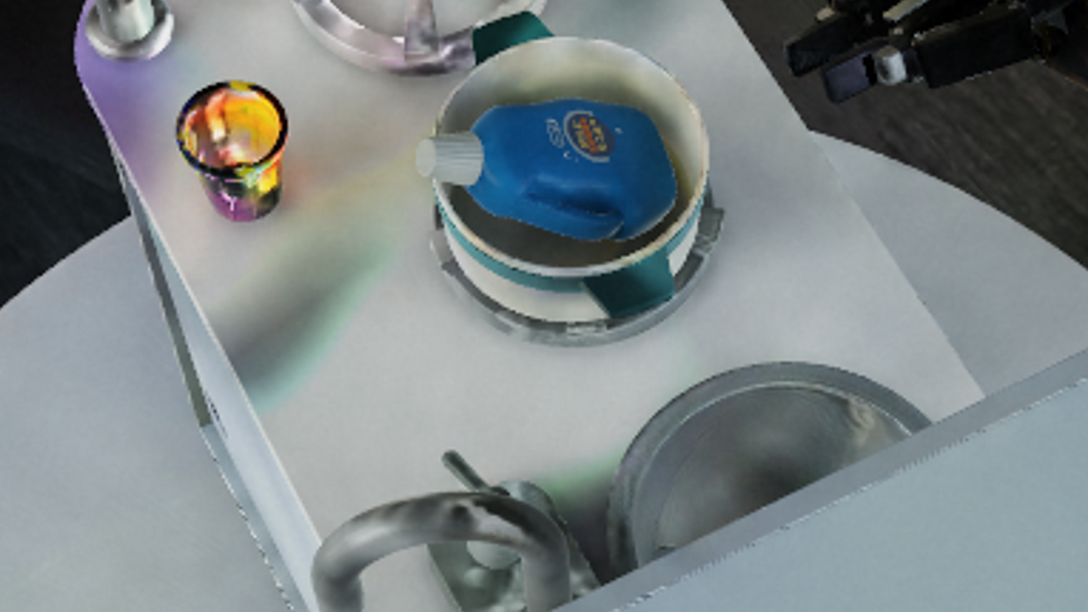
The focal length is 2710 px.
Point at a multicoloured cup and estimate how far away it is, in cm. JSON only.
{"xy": [237, 149], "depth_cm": 128.9}
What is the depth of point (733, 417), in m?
1.25
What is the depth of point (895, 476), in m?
0.81
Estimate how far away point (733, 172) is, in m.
1.30
